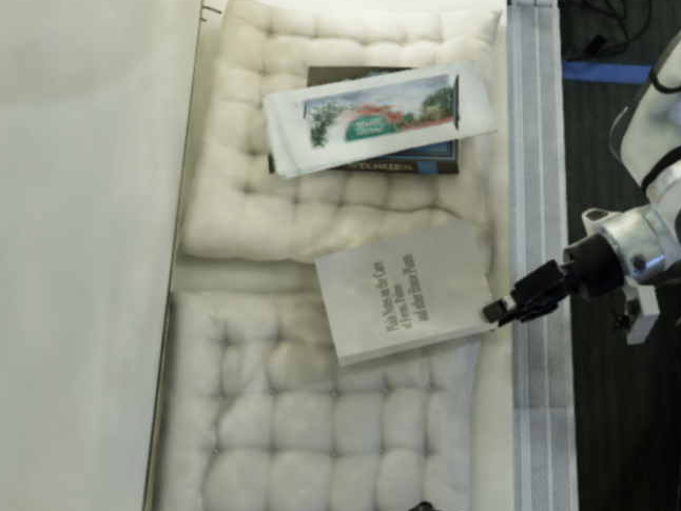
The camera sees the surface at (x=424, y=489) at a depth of 4.1 ft.
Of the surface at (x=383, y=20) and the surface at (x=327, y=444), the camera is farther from the surface at (x=383, y=20).
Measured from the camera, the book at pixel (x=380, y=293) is 4.2 ft away.
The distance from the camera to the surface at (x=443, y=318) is 4.1 ft.
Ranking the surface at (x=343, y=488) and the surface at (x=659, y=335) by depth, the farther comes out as the surface at (x=659, y=335).
